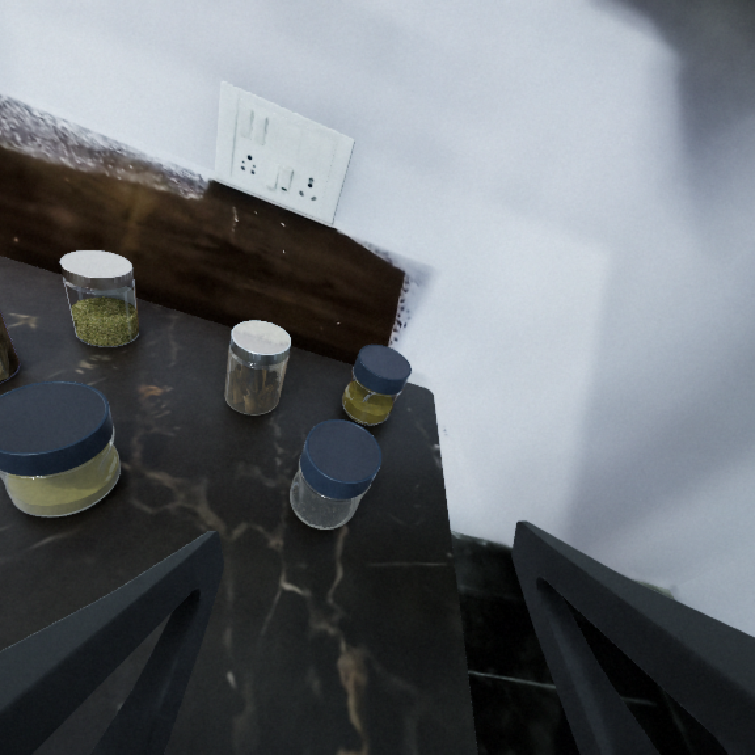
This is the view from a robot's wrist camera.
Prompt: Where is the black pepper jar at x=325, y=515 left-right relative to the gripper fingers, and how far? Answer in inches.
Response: Left 1.8in

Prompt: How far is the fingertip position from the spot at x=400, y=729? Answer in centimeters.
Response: 32.5cm

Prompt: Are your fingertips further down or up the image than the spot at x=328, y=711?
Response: Up

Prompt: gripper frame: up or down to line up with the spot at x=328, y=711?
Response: Down

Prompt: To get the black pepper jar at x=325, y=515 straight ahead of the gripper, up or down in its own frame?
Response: Down

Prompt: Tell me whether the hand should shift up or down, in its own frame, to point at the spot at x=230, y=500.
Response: Down

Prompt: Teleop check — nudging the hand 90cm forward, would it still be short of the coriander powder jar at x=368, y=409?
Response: No

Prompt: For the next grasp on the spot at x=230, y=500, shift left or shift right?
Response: Left

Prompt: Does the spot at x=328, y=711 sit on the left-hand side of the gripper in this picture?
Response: Yes

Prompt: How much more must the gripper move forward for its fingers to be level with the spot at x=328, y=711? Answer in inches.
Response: 4.3in

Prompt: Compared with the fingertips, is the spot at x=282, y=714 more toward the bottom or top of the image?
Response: Bottom

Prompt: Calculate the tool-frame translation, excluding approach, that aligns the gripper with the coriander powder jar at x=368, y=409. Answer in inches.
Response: Right 0.2in / down 5.3in

